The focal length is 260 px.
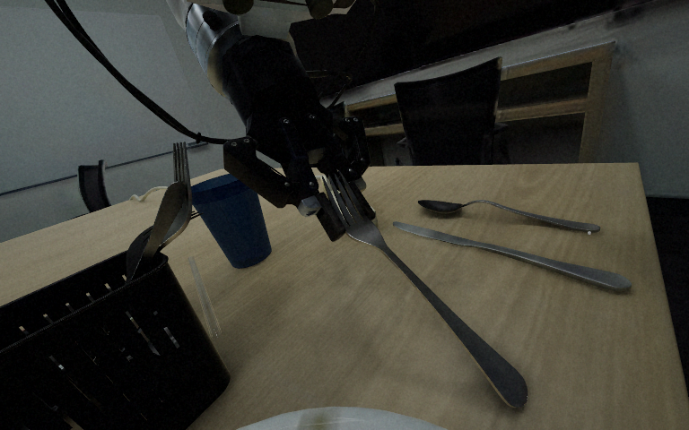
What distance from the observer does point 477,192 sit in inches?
15.95

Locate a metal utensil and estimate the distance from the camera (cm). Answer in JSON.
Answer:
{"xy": [178, 189], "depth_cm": 16.3}

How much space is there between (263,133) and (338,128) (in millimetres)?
74

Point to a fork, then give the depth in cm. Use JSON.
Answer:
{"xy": [489, 361], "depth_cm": 15.0}

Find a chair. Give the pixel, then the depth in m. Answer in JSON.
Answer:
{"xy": [453, 126], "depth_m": 1.250}

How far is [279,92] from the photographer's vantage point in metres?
0.212

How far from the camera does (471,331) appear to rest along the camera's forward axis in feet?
0.525

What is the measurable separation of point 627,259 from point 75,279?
41.5 centimetres

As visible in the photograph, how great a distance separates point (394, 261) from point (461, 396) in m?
0.088

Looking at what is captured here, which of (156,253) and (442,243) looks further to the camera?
(442,243)

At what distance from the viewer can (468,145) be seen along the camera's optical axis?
4.173ft

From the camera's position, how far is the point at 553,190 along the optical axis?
356 mm

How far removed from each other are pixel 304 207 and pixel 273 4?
15.1 cm

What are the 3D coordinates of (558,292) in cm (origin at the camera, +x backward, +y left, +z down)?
(-20.3, -17.0, 6.2)

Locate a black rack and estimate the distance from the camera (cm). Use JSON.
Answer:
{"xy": [187, 370], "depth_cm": 16.6}

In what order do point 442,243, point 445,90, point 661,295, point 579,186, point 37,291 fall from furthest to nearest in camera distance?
point 445,90 > point 579,186 > point 442,243 > point 661,295 > point 37,291

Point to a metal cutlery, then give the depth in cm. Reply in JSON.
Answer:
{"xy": [591, 274], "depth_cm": 20.5}

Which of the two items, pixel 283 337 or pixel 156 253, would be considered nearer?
pixel 156 253

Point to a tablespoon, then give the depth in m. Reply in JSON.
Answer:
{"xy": [436, 204], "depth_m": 0.387}

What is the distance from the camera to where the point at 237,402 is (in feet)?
0.589

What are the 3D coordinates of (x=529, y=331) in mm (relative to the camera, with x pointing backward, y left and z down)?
(-180, -130, 82)

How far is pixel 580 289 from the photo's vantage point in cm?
20.1

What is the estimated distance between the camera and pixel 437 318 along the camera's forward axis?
0.206m
